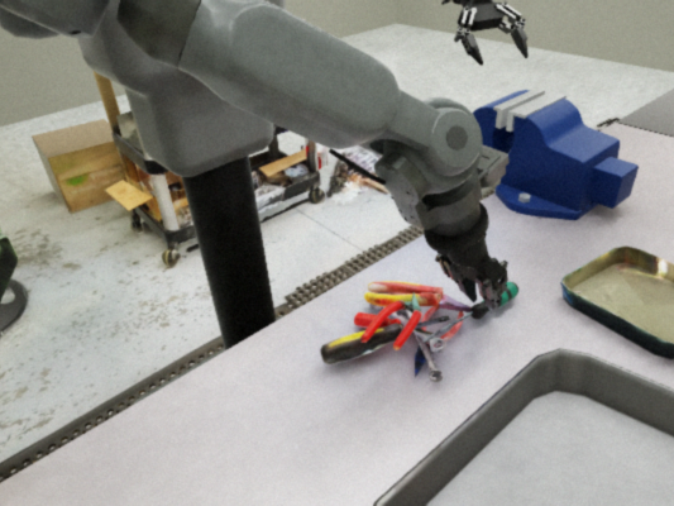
The camera sees the shallow tray @ (650, 299) at a depth of 77 cm.
In the real scene, pixel (113, 291) and the shallow tray @ (650, 299) are separated by 211 cm, point to point.
The camera is separated from pixel (252, 87) by 43 cm.
The photo places pixel (533, 426) at a depth of 60 cm.
